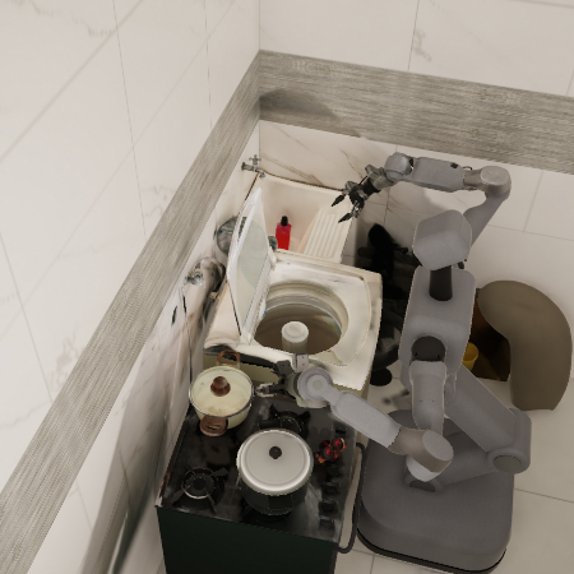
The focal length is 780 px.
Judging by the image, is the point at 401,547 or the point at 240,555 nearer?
the point at 240,555

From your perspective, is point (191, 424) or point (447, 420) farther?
point (447, 420)

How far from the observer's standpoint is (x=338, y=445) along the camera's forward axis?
2.433 m

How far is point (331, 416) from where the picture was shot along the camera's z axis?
2612 mm

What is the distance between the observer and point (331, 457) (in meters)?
2.400

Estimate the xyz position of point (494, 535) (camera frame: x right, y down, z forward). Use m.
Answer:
(0.767, 0.918, 2.912)

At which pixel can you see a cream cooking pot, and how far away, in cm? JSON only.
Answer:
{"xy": [237, 419], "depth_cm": 246.7}

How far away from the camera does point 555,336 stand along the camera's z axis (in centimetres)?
330.9

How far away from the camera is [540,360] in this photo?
11.060 feet

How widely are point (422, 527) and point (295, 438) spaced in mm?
895

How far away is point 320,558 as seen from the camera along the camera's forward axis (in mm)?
2376

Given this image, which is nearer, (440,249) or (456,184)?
(440,249)

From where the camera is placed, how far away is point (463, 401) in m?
2.643

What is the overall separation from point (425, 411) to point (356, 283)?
0.896 meters

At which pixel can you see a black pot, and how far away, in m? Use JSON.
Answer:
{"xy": [296, 496], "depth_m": 2.253}

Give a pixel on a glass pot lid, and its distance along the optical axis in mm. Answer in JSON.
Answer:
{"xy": [230, 396], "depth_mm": 2460}

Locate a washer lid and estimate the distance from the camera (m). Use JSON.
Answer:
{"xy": [250, 250], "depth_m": 2.698}

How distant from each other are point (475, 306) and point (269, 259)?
3.464 ft

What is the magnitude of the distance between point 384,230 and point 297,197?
40.0 centimetres

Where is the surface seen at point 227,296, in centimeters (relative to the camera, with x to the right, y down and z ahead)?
(-21.4, 3.4, 283.0)

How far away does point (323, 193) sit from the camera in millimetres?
3331
